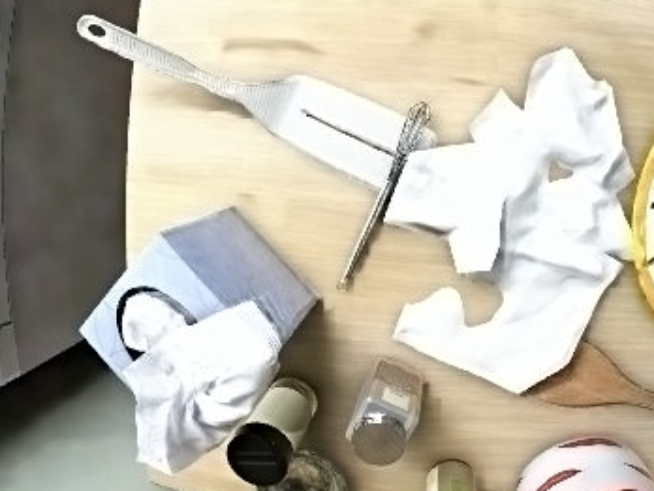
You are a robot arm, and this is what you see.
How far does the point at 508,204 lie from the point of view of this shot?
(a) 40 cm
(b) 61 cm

a

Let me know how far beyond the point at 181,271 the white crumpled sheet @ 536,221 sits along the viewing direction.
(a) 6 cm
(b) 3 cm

a

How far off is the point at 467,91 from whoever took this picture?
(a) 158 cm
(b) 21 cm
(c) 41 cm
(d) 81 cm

c

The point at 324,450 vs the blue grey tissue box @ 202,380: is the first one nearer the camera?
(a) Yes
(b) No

b

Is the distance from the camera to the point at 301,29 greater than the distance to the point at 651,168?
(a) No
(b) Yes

b

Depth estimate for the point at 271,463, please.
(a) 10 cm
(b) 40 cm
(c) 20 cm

b

